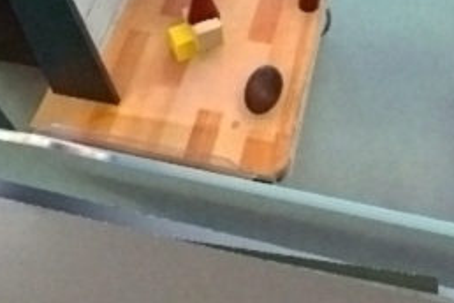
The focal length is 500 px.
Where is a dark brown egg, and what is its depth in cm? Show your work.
Position in the image: (256, 94)
Opposite edges: (263, 65), (263, 114)
Apparent span = 114 - 65 = 49 px
True span ≈ 5.3 cm
Depth = focal length * true span / apparent span = 500 * 5.3 / 49 = 54.1 cm
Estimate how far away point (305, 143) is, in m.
1.14
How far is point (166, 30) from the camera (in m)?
0.63
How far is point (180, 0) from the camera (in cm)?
65.3
